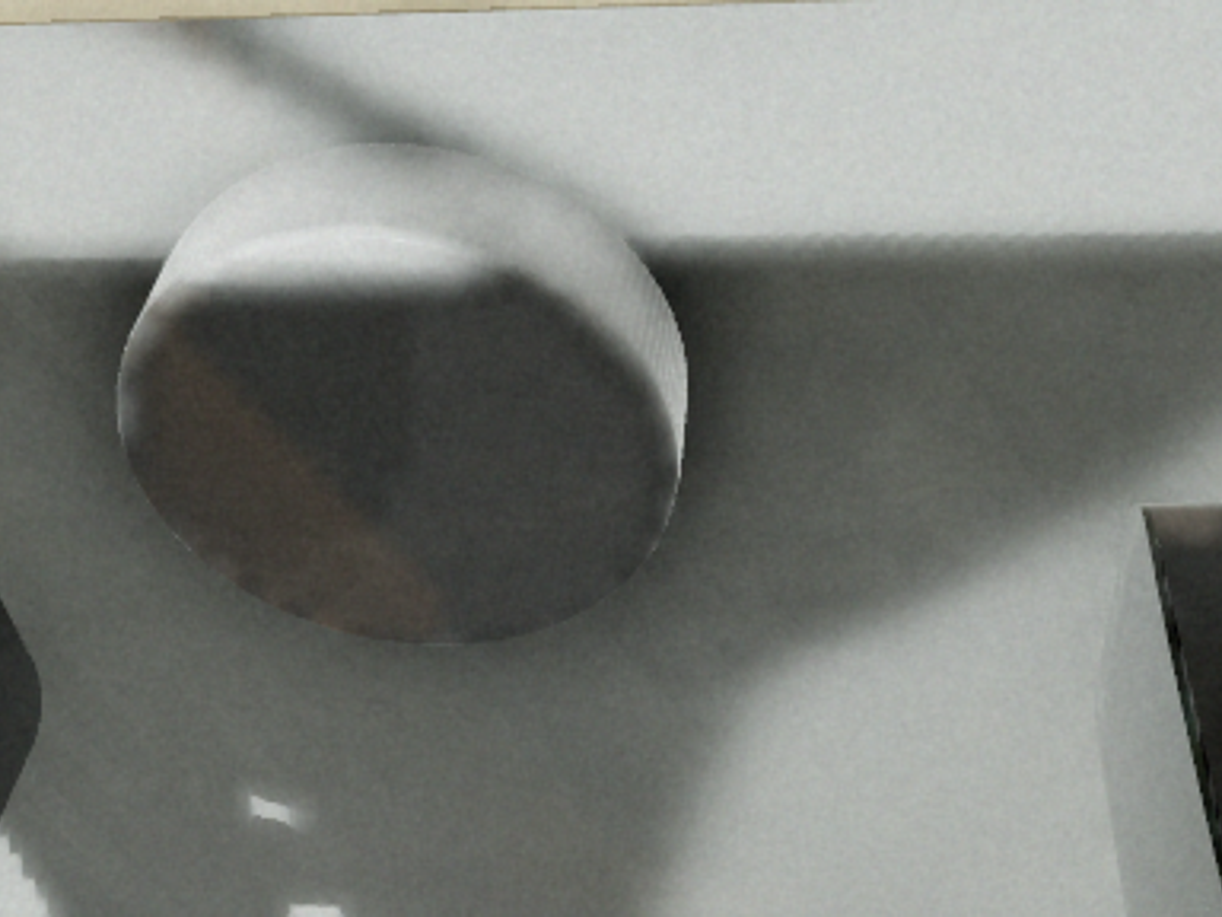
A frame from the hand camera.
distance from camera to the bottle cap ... 11.4 cm
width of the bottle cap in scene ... 3.8 cm
